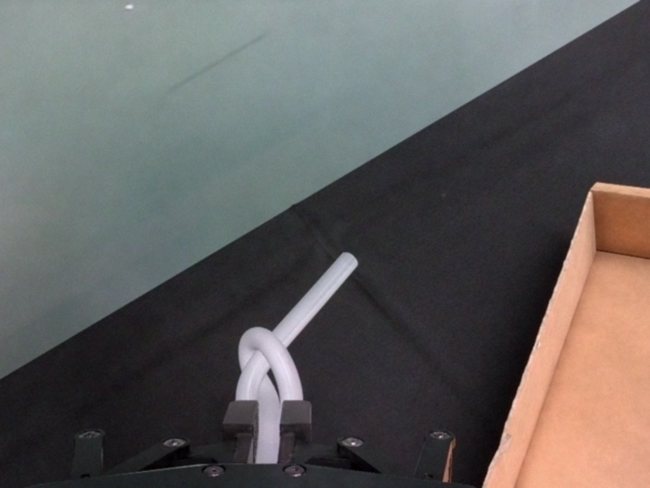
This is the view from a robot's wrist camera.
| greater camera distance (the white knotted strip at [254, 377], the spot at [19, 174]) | the spot at [19, 174] |
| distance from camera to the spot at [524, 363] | 27.3 centimetres |
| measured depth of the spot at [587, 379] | 25.9 centimetres |
